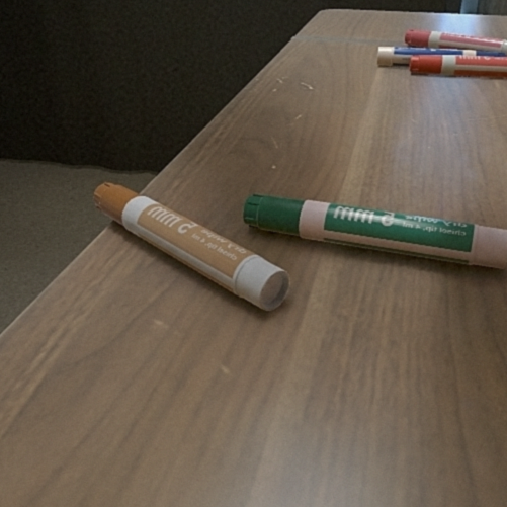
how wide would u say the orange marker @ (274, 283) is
Approx. 0.7 in.
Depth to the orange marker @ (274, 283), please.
Approx. 8.7 in.
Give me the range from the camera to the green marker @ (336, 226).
Approx. 10.0 in.
